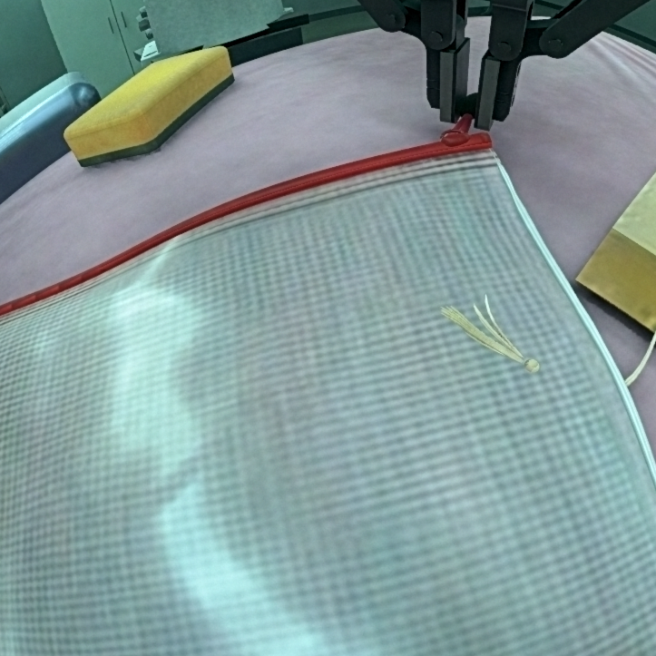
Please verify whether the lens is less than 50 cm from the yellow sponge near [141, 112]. Yes
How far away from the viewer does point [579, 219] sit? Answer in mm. Around 137 mm
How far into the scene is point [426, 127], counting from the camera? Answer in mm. Around 190 mm
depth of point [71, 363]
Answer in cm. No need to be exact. Around 12 cm
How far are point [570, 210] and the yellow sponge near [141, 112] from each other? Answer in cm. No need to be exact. Around 22 cm
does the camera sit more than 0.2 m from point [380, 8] No
